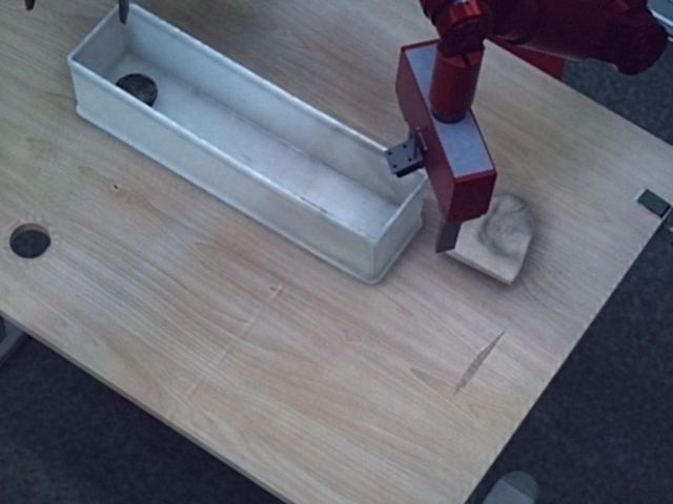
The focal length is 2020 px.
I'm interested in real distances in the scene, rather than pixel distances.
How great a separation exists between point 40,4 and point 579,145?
0.642m

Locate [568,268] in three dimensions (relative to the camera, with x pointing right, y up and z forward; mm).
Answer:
(252, -18, 2194)

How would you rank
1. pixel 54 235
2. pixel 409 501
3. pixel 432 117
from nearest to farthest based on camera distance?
pixel 432 117 < pixel 409 501 < pixel 54 235

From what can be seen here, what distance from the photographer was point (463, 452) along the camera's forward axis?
2082mm

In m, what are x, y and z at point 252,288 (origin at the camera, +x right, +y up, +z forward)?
(-0.090, -0.039, 2.165)

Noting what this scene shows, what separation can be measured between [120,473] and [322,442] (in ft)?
2.413

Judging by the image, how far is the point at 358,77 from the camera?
2.305 metres

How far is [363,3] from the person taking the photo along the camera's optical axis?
7.732ft

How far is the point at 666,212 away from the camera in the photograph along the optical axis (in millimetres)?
2233

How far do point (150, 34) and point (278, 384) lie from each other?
1.404 feet

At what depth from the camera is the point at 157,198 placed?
2.215 meters

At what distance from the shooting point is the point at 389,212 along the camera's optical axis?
220.5 centimetres

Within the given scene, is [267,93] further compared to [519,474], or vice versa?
[519,474]

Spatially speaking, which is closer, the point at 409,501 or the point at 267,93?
the point at 409,501

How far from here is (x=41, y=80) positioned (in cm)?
228.5

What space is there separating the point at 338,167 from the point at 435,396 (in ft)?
0.943

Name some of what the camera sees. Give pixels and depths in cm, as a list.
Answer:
- long white box (333, 171): 223.0 cm

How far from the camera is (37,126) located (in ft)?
7.396
